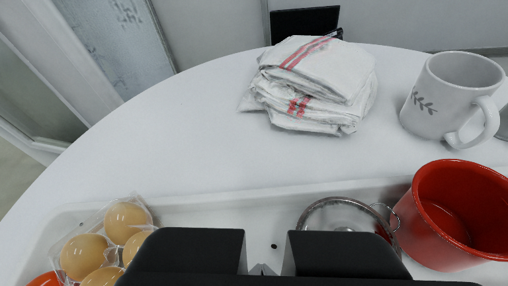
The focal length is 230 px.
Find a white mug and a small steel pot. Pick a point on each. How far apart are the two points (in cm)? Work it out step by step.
White mug: pixel (456, 96), depth: about 27.4 cm
Small steel pot: pixel (379, 216), depth: about 23.6 cm
Offset in the image plane: about 17.3 cm
Depth offset = 27.4 - 23.6 = 3.8 cm
Straight-line distance = sqrt(offset in the image plane^2 + depth offset^2) = sqrt(17.3^2 + 3.8^2) = 17.7 cm
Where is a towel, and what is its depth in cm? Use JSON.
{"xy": [324, 69], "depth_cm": 33.7}
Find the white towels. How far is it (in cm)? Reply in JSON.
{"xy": [319, 112], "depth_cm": 33.5}
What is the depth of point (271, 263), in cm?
25.6
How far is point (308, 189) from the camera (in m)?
0.278
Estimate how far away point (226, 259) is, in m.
0.040
